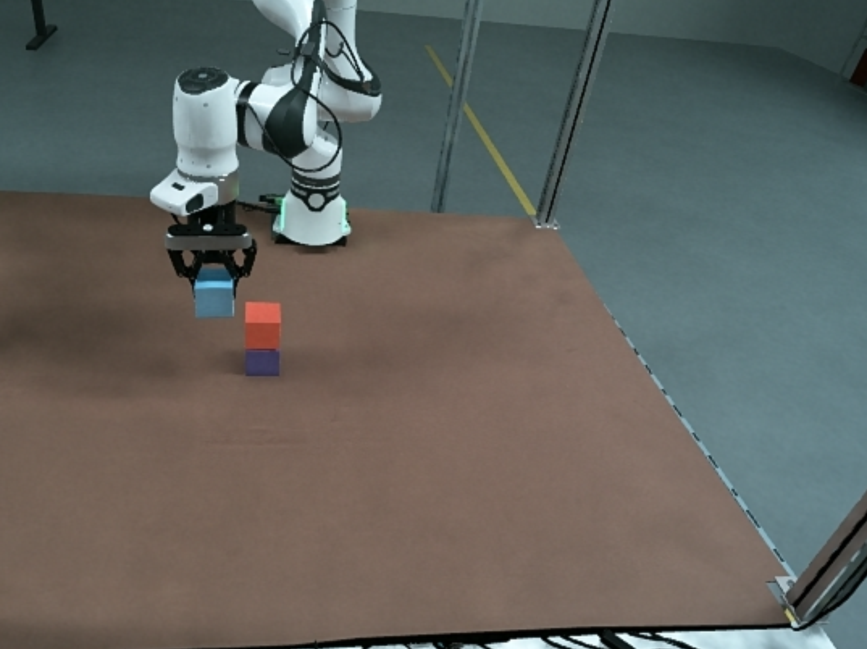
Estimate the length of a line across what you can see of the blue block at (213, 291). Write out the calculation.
Physical span ~ 8.1 cm
Edge pixels: (213, 268), (213, 317)
Span in pixels = 317 - 268 = 49 px
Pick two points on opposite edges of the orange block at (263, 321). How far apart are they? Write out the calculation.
Physical span ~ 8.4 cm
Edge pixels: (263, 301), (263, 348)
Span in pixels = 348 - 301 = 47 px
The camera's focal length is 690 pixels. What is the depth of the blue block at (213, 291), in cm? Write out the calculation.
Distance from the camera = focal length * physical span / span in pixels = 690 * 8.1 / 49 = 114.1 cm
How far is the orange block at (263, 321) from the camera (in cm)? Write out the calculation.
Distance from the camera = focal length * physical span / span in pixels = 690 * 8.4 / 47 = 123.3 cm
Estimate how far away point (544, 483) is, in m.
1.109
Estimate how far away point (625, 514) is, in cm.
107.5
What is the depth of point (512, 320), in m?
1.486
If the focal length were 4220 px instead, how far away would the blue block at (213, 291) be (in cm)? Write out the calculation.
Distance from the camera = focal length * physical span / span in pixels = 4220 * 8.1 / 49 = 697.6 cm
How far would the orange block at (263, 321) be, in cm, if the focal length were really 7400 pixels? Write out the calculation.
Distance from the camera = focal length * physical span / span in pixels = 7400 * 8.4 / 47 = 1322.6 cm
